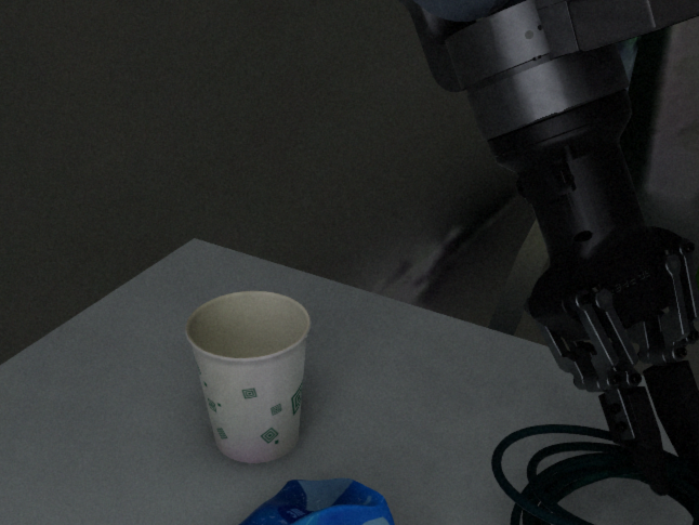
Operator: How far back from the lens is the white paper cup at 253,396?
A. 14.4 inches B. 37.5 inches C. 23.3 inches
Robot: C
Operator: Which is the far one, the spot at 617,290 or the spot at 181,407?
A. the spot at 181,407 B. the spot at 617,290
Robot: A
Operator: From where this photo was taken, how far away is the spot at 445,425?
A. 25.7 inches B. 16.6 inches
Robot: A
